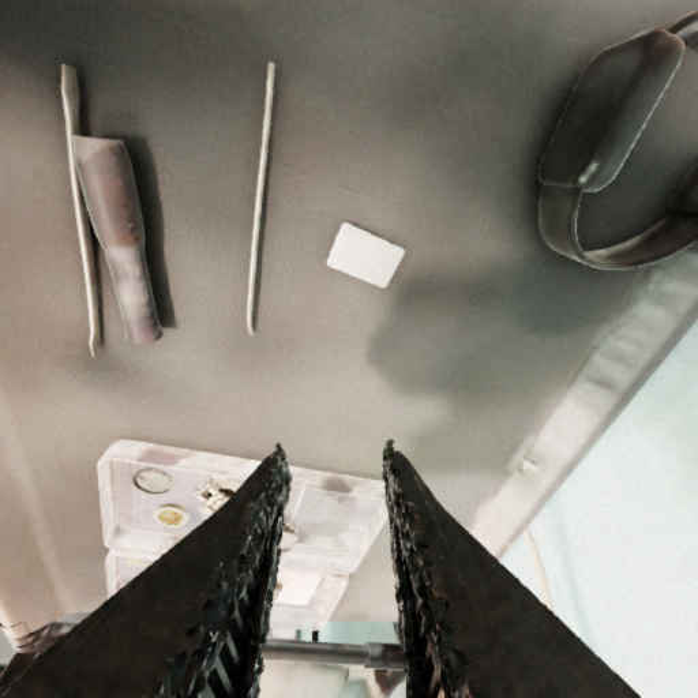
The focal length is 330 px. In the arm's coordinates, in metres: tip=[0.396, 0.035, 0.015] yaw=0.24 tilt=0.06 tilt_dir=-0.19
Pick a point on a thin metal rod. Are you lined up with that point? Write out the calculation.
Thin metal rod: at (254, 265)
Spot straight below the gripper: (333, 355)
Gap right in the image ≈ -0.033 m
Gap up in the image ≈ 0.050 m
Image right, in the arm's axes = (cos(yaw), sin(yaw)) = (cos(0.24), sin(0.24)) = (0.971, 0.238)
Image up, in the arm's axes = (-sin(yaw), cos(yaw)) = (-0.238, 0.971)
Move = gap right × image right + gap up × image up = -0.033 × (0.971, 0.238) + 0.050 × (-0.238, 0.971) = (-0.044, 0.041) m
Target = tip + move = (0.396, 0.035) + (-0.044, 0.041) = (0.352, 0.076) m
Distance to move = √((-0.044)² + 0.041²) = 0.060 m
Lined up (within 0.02 m)? 0.060 ≥ 0.02, so no
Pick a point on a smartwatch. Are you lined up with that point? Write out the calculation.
Smartwatch: at (605, 112)
Spot straight below the gripper: (333, 355)
Gap right in the image ≈ 0.088 m
Gap up in the image ≈ 0.102 m
Image right, in the arm's axes = (cos(yaw), sin(yaw)) = (cos(0.24), sin(0.24)) = (0.971, 0.238)
Image up, in the arm's axes = (-sin(yaw), cos(yaw)) = (-0.238, 0.971)
Move = gap right × image right + gap up × image up = 0.088 × (0.971, 0.238) + 0.102 × (-0.238, 0.971) = (0.061, 0.120) m
Target = tip + move = (0.396, 0.035) + (0.061, 0.120) = (0.457, 0.155) m
Distance to move = √(0.061² + 0.120²) = 0.135 m
Lined up (within 0.02 m)? 0.135 ≥ 0.02, so no
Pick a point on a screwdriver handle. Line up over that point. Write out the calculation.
Screwdriver handle: at (117, 179)
Spot straight below the gripper: (333, 355)
Gap right in the image ≈ -0.073 m
Gap up in the image ≈ 0.084 m
Image right, in the arm's axes = (cos(yaw), sin(yaw)) = (cos(0.24), sin(0.24)) = (0.971, 0.238)
Image up, in the arm's axes = (-sin(yaw), cos(yaw)) = (-0.238, 0.971)
Move = gap right × image right + gap up × image up = -0.073 × (0.971, 0.238) + 0.084 × (-0.238, 0.971) = (-0.091, 0.064) m
Target = tip + move = (0.396, 0.035) + (-0.091, 0.064) = (0.305, 0.099) m
Distance to move = √((-0.091)² + 0.064²) = 0.111 m
Already lined up (within 0.02 m)? 0.111 ≥ 0.02, so no
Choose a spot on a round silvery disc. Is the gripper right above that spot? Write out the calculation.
Round silvery disc: at (147, 484)
Spot straight below the gripper: (333, 355)
Gap right in the image ≈ -0.118 m
Gap up in the image ≈ -0.087 m
Image right, in the arm's axes = (cos(yaw), sin(yaw)) = (cos(0.24), sin(0.24)) = (0.971, 0.238)
Image up, in the arm's axes = (-sin(yaw), cos(yaw)) = (-0.238, 0.971)
Move = gap right × image right + gap up × image up = -0.118 × (0.971, 0.238) + (-0.087) × (-0.238, 0.971) = (-0.094, -0.113) m
Target = tip + move = (0.396, 0.035) + (-0.094, -0.113) = (0.302, -0.078) m
Distance to move = √((-0.094)² + (-0.113)²) = 0.147 m
Lined up (within 0.02 m)? 0.147 ≥ 0.02, so no
